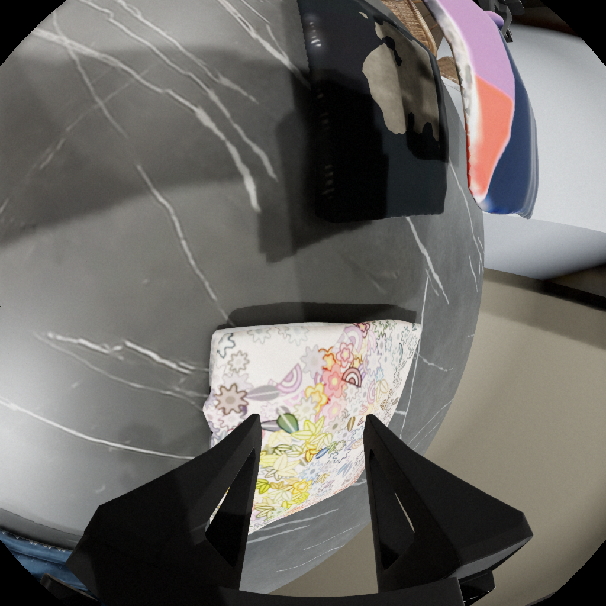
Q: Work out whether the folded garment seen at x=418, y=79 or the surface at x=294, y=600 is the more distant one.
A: The folded garment seen at x=418, y=79.
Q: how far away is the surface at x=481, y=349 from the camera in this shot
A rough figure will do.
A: Roughly 109 cm.
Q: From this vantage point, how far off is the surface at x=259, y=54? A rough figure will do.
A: Roughly 15 cm.
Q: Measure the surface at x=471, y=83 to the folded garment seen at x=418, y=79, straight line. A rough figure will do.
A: Roughly 19 cm.
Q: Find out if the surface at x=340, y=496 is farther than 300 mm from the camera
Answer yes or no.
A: Yes.
